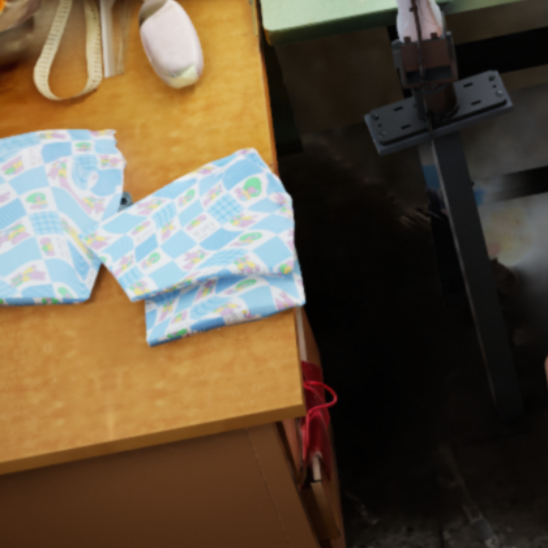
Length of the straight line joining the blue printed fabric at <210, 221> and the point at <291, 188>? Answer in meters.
They're about 1.14 m apart.
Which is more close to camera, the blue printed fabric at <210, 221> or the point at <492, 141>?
The blue printed fabric at <210, 221>.
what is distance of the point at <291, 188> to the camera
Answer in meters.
It's about 5.44 m away.
